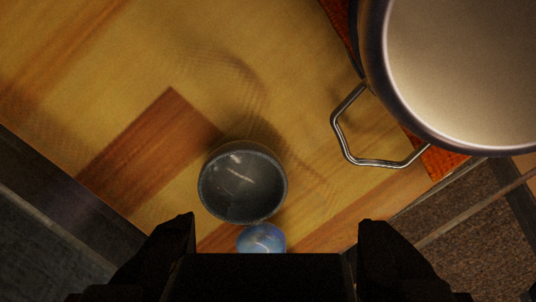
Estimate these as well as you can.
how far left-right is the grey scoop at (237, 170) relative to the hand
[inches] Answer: Left by 0.7 in.
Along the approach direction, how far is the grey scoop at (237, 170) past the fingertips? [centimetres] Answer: Approximately 6.4 cm.
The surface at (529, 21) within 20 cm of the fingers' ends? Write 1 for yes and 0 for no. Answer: 1
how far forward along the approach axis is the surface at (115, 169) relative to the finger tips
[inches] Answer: Approximately 2.8 in.
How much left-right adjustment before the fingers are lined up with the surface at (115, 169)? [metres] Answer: Left by 0.071 m.
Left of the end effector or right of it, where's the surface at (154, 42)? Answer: Left.
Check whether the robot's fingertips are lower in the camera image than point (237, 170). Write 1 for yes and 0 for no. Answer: 1.
